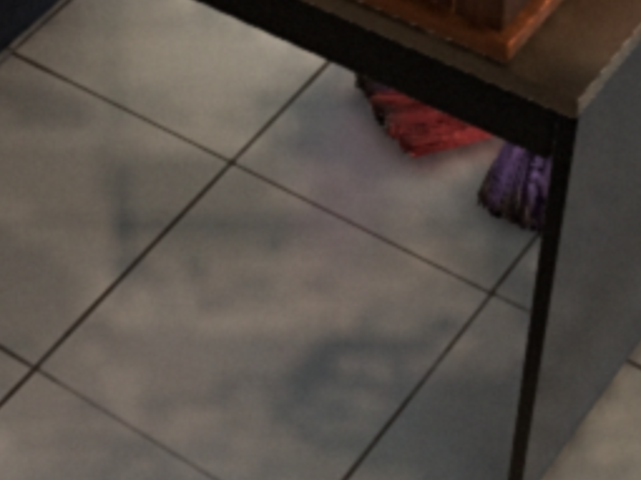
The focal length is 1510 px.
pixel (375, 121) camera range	6.8 feet.
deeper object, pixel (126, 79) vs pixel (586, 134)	Pixel (126, 79).
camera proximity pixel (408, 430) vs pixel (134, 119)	Pixel (408, 430).
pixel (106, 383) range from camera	5.9 feet.
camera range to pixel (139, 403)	5.9 feet.
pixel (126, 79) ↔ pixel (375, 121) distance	1.2 feet.
